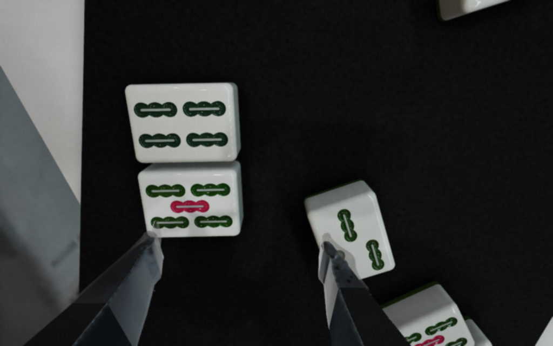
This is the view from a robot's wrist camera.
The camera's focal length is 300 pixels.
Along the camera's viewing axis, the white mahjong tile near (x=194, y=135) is 0.126 m out.
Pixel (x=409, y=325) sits 0.158 m from the camera.
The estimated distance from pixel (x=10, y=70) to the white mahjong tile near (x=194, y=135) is 0.100 m.
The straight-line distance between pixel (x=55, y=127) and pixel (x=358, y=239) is 0.161 m.
